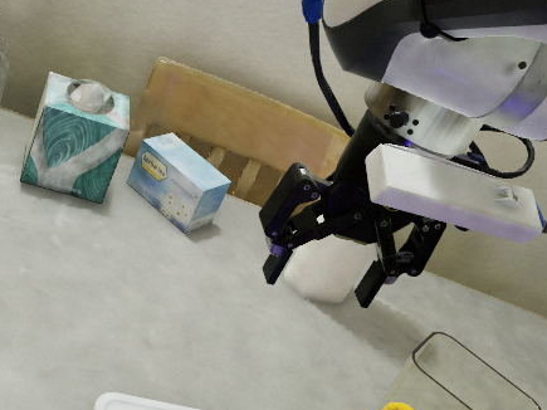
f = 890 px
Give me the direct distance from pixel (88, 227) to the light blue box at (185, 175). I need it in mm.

158

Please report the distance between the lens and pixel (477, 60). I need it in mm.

521

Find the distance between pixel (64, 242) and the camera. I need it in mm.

1157

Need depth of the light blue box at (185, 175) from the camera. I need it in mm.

1263

